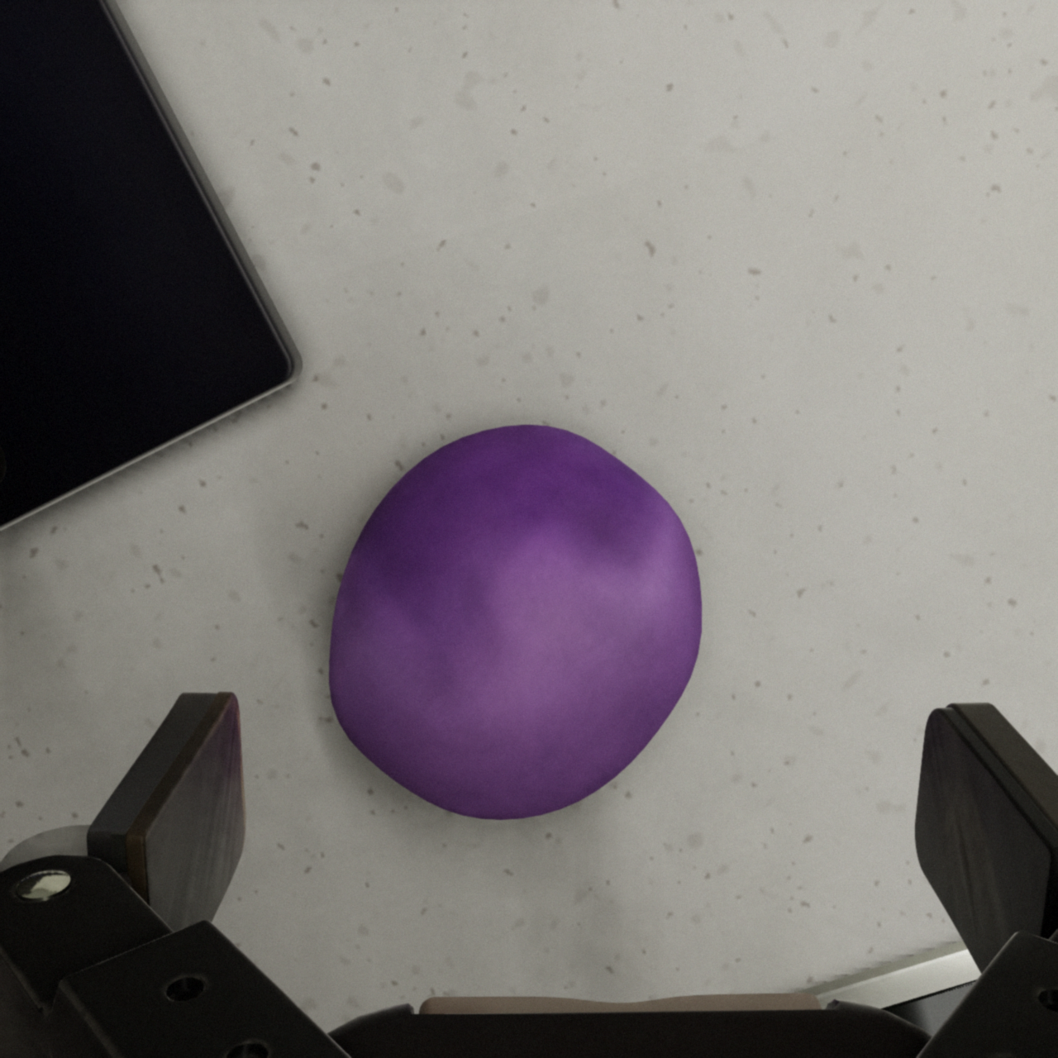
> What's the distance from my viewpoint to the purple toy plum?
226 millimetres.
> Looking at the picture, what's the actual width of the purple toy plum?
74 millimetres.
